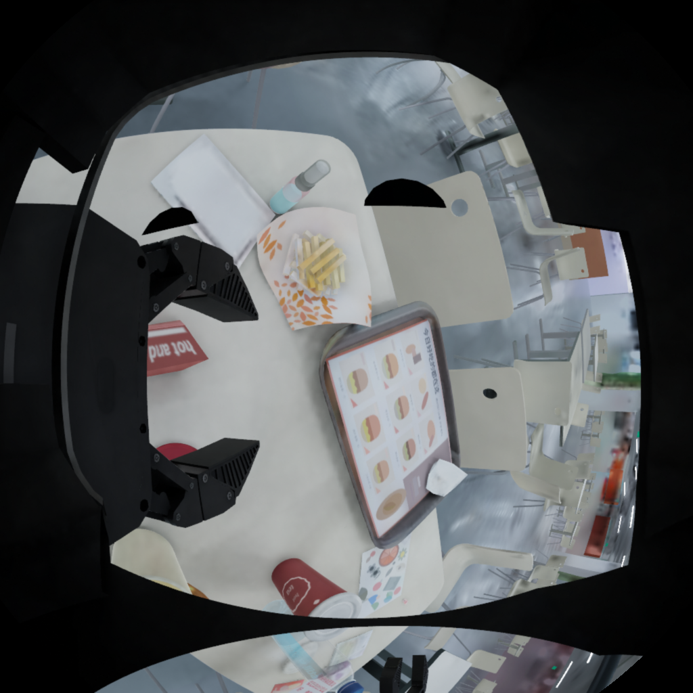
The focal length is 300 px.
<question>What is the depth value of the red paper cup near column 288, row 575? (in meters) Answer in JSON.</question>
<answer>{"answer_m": 0.326}</answer>
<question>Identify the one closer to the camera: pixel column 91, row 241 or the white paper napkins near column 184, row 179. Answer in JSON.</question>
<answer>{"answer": "pixel column 91, row 241"}</answer>
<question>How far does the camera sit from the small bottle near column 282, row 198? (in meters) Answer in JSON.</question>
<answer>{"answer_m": 0.336}</answer>
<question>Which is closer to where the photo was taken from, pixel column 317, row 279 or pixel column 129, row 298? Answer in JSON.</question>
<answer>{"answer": "pixel column 129, row 298"}</answer>
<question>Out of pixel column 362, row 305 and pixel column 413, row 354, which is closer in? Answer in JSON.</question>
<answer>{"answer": "pixel column 362, row 305"}</answer>
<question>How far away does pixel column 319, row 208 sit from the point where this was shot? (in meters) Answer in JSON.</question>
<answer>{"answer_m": 0.389}</answer>
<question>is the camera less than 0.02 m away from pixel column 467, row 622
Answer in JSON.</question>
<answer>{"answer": true}</answer>
